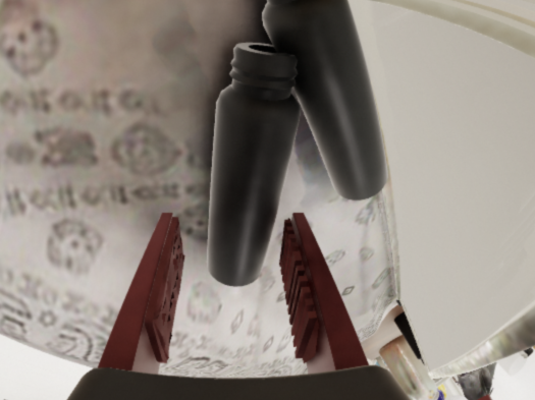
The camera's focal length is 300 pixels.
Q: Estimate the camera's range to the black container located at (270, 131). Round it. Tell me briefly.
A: Estimated at 3 inches.
